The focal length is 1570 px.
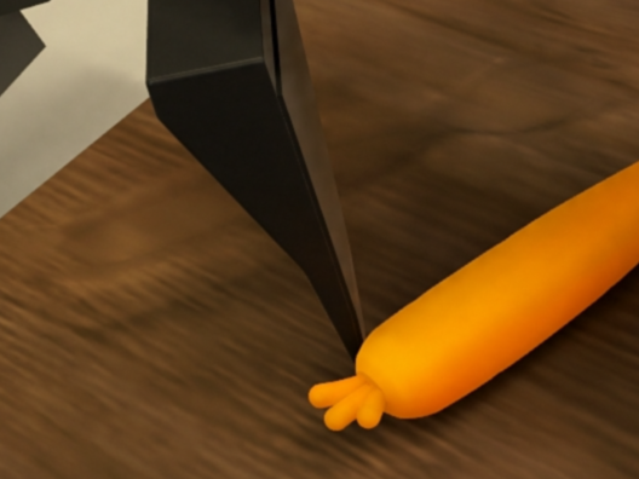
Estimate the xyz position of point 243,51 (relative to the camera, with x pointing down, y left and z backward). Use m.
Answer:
(-0.032, 0.013, -0.264)

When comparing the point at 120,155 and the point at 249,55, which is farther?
the point at 120,155

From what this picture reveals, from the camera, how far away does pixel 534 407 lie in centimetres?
30.6

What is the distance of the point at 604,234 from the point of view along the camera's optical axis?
0.31 meters

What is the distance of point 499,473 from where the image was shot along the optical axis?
0.971 feet

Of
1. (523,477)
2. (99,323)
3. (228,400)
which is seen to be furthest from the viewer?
(99,323)

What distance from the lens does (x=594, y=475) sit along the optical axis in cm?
29.2

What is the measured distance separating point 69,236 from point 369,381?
0.335 ft

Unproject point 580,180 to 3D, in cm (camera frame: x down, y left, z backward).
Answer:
(-1.3, -5.8, -35.2)

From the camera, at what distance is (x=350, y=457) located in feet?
1.00

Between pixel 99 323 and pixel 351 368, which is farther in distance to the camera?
pixel 99 323

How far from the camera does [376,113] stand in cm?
38.4

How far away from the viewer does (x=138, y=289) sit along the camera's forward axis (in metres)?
0.35

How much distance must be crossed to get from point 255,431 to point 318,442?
0.01 meters

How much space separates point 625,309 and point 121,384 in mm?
106

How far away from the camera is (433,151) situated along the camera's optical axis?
36.9cm
